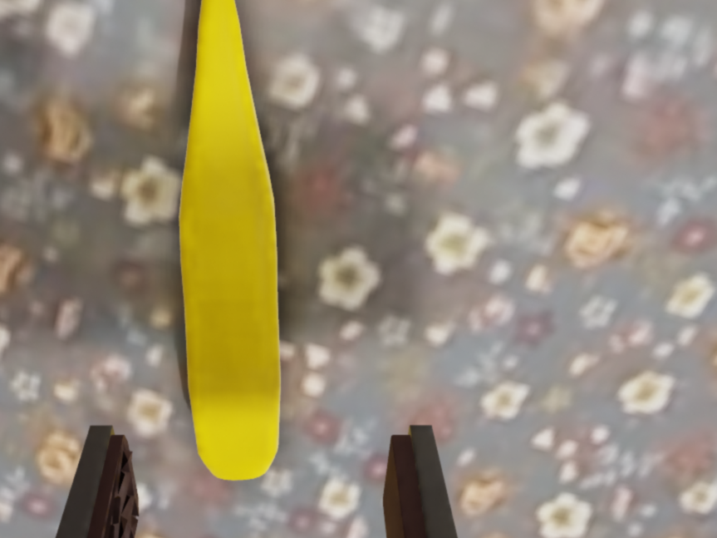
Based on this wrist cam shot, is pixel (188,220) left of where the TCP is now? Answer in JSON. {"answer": true}
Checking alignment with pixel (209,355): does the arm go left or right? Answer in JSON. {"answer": "left"}
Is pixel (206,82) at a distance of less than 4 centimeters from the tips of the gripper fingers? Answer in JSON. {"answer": false}
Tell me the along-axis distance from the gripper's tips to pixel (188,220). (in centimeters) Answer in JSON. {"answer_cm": 3.2}
